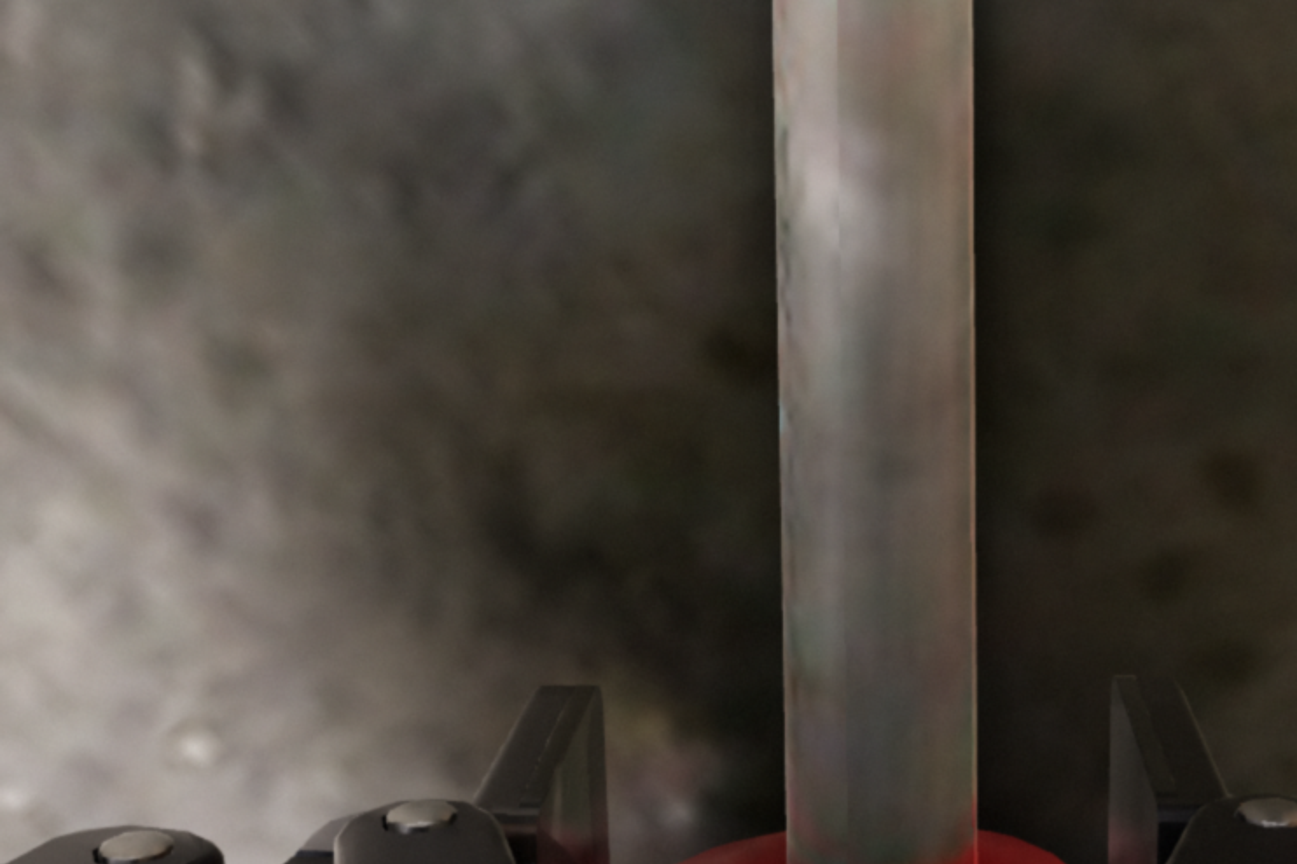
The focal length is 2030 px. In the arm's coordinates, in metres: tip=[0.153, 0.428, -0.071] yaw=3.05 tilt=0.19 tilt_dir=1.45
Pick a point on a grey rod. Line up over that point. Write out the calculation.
Grey rod: at (860, 439)
Going straight down, the gripper lands at: (862, 690)
Offset right in the image ≈ 0.001 m
Offset up in the image ≈ 0.026 m
Image right, in the arm's axes = (cos(yaw), sin(yaw)) = (cos(3.05), sin(3.05)) = (-0.996, 0.091)
Image up, in the arm's axes = (-sin(yaw), cos(yaw)) = (-0.091, -0.996)
Move = offset right * image right + offset up * image up = 0.001 * (-0.996, 0.091) + 0.026 * (-0.091, -0.996) = (-0.003, -0.026) m
Target = tip + move = (0.153, 0.428) + (-0.003, -0.026) = (0.150, 0.402) m
Distance to move = sqrt((-0.003)^2 + (-0.026)^2) = 0.026 m
Lined up to begin with (within 0.02 m)? 0.026 >= 0.02, so no
